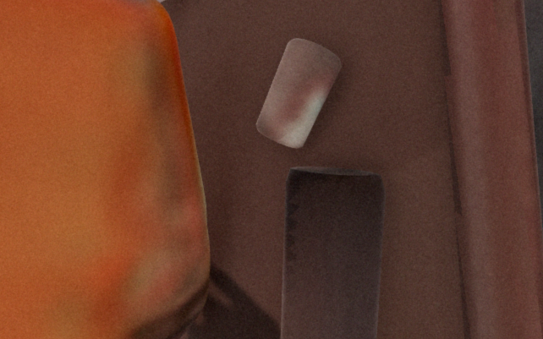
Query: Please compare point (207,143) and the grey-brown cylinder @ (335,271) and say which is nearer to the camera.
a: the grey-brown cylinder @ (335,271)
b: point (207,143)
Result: a
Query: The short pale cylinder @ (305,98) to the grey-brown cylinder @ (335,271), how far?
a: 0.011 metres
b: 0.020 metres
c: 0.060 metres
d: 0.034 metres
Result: c
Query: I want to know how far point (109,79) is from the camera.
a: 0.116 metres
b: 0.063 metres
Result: b
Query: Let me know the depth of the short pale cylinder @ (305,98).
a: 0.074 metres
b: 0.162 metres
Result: a
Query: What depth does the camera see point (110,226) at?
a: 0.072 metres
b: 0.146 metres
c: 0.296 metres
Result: a
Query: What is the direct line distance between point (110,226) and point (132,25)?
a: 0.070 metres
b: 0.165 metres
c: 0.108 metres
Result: a
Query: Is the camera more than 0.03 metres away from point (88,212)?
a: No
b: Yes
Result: b
